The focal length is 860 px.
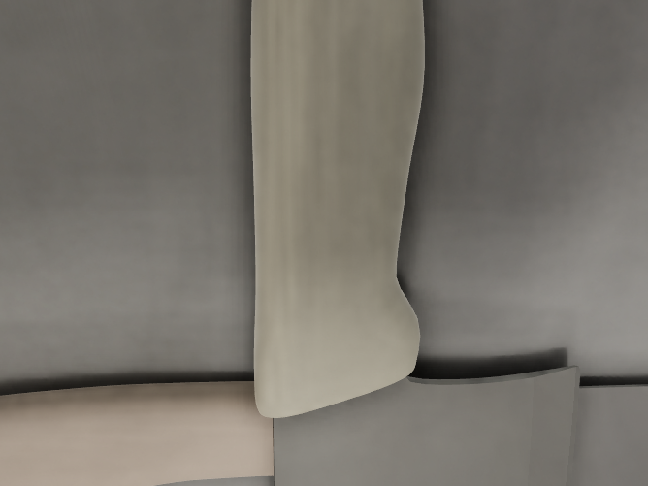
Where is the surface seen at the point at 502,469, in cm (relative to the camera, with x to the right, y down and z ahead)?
(3.7, 4.7, 18.0)

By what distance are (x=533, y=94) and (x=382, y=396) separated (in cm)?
6.3

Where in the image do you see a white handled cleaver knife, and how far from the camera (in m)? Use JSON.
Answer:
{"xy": [485, 468], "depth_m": 0.179}

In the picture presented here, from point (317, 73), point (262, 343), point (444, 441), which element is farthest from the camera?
point (444, 441)

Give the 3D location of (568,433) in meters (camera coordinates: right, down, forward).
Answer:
(0.050, 0.039, 0.180)

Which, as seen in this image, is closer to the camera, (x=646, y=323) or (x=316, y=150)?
(x=316, y=150)

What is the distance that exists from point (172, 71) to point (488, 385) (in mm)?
86

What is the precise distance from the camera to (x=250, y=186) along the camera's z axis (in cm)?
16.2

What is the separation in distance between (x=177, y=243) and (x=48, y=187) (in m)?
0.03

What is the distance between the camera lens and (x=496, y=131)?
0.16m

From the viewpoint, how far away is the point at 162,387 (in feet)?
0.56

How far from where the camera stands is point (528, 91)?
0.521 ft

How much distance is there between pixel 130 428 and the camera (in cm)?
16.7

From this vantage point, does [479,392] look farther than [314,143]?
Yes

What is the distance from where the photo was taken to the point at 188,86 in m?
0.15

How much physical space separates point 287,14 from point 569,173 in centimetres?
6.6

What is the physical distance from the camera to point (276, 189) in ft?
0.46

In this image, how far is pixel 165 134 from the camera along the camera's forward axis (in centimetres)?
15.7
